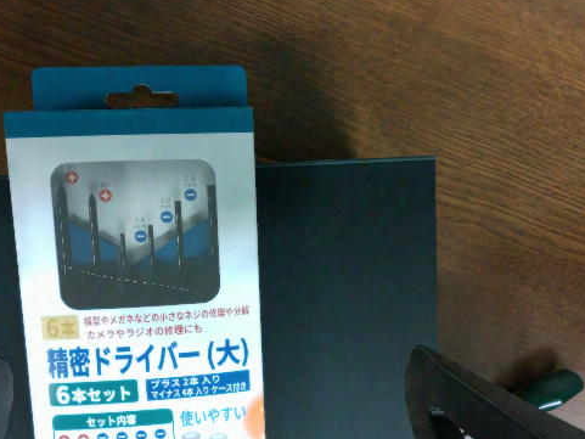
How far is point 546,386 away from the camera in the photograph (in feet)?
0.816

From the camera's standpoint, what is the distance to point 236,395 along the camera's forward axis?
120mm

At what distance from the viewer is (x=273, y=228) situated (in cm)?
13.9

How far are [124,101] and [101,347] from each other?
14.5 centimetres

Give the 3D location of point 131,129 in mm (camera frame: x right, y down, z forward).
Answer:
(-50, -28, 109)

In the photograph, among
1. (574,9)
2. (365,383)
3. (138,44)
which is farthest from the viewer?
(574,9)

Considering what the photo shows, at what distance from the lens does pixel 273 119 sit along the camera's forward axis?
216mm

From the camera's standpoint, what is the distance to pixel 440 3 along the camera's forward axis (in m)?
0.227

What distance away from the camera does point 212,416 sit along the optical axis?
118 mm

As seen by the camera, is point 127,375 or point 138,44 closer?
point 127,375

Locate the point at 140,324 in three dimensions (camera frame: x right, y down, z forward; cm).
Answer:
(-4.9, 3.4, 11.1)

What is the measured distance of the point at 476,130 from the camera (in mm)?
239

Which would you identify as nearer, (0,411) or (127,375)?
(0,411)

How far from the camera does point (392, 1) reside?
22.2 cm

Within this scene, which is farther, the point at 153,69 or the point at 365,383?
the point at 365,383

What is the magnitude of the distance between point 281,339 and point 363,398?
0.138 feet

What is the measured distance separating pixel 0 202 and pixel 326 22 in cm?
19.0

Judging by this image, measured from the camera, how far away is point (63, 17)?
0.623 ft

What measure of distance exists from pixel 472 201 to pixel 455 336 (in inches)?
3.52

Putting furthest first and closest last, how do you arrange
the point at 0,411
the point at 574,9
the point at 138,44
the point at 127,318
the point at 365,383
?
1. the point at 574,9
2. the point at 138,44
3. the point at 365,383
4. the point at 127,318
5. the point at 0,411

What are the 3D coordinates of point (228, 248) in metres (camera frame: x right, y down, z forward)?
(-0.021, 0.010, 0.116)

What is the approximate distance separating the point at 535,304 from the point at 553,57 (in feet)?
0.517
